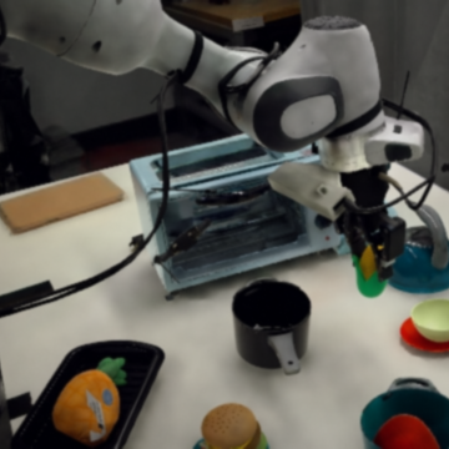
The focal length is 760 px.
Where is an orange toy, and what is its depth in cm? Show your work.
Pixel: (81, 407)
Endpoints: (67, 382), (119, 409)
Size in pixels = sqrt((119 - 67)^2 + (409 - 382)^2) = 59 px
True size: about 7.7 cm
Distance = focal length * true size / size in pixels = 760 * 7.7 / 59 = 99.2 cm
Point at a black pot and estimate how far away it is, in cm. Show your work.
Pixel: (256, 309)
Endpoints: (267, 369), (273, 278)
Size in pixels = sqrt((273 - 267)^2 + (369 - 278)^2) = 91 px
True size: about 13.7 cm
Distance = focal length * true size / size in pixels = 760 * 13.7 / 91 = 114.4 cm
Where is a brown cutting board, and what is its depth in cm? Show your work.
Pixel: (95, 190)
Endpoints: (2, 220), (115, 183)
Size in pixels = sqrt((115 - 2)^2 + (220 - 183)^2) = 119 px
True size: about 26.6 cm
Distance = focal length * true size / size in pixels = 760 * 26.6 / 119 = 169.9 cm
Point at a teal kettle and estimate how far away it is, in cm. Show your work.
Pixel: (413, 272)
Endpoints: (417, 293), (443, 225)
Size in pixels = sqrt((443 - 417)^2 + (293 - 225)^2) = 73 px
True size: about 11.8 cm
Distance = focal length * true size / size in pixels = 760 * 11.8 / 73 = 122.8 cm
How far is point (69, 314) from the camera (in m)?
1.29
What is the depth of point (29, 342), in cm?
123.0
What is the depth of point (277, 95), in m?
0.83
